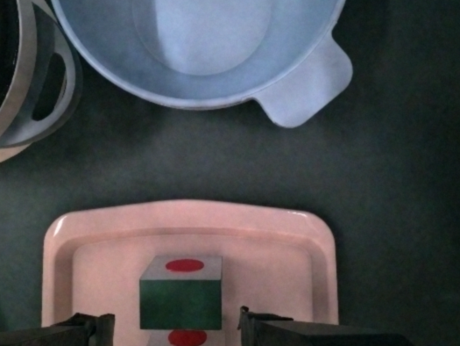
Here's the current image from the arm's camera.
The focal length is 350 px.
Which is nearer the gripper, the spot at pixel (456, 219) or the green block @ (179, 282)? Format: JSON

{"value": "green block @ (179, 282)"}

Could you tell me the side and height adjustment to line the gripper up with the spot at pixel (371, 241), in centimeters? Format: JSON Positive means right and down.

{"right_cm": 9.9, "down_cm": -2.0}

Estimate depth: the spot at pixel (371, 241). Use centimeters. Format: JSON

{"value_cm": 18.3}

